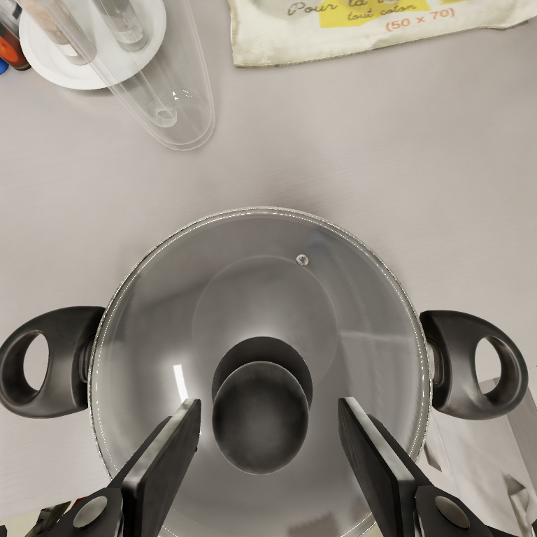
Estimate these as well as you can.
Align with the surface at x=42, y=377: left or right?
left
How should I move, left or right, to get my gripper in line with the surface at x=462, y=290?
right
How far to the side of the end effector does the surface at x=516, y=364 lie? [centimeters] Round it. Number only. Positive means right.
+18
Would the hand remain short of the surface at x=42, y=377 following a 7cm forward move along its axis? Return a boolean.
true
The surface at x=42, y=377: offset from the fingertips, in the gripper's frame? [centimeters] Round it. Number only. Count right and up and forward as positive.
[-31, -6, +14]
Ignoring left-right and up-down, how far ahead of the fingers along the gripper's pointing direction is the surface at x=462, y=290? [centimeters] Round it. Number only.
14
